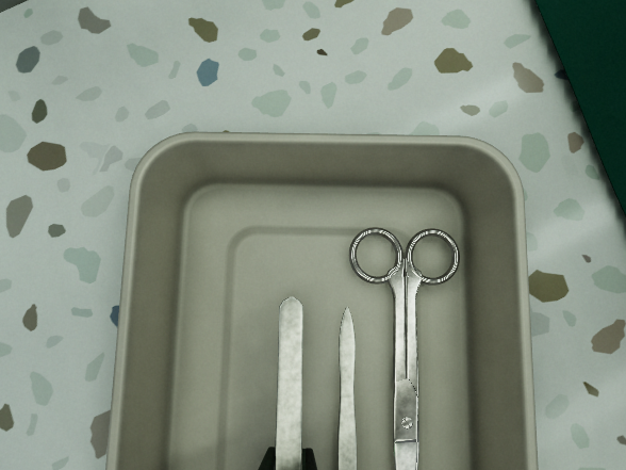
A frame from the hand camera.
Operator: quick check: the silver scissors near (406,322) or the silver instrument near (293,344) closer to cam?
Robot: silver instrument
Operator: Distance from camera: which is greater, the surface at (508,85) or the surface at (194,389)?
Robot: surface at (508,85)
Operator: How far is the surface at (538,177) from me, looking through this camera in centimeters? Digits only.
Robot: 20.3
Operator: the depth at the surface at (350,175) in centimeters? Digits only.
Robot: 19.2
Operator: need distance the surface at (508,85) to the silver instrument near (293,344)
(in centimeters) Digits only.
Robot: 17.9
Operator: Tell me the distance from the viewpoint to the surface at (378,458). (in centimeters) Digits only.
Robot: 17.5
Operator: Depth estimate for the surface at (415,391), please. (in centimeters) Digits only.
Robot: 17.6
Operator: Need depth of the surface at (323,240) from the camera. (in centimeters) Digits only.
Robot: 19.4
